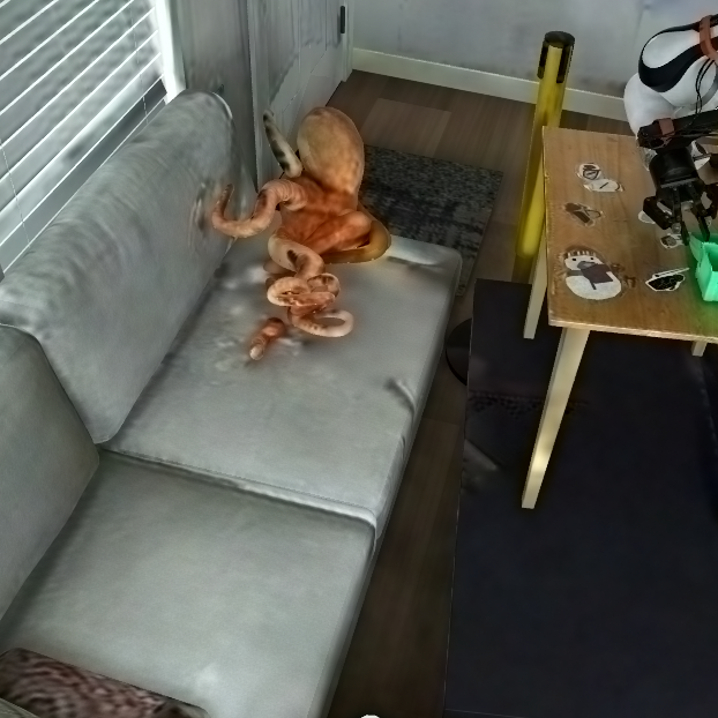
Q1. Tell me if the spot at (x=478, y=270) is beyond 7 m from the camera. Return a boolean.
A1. false

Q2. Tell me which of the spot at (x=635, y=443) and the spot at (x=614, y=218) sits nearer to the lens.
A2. the spot at (x=614, y=218)

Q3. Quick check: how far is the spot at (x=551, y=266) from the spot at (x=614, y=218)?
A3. around 0.20 m

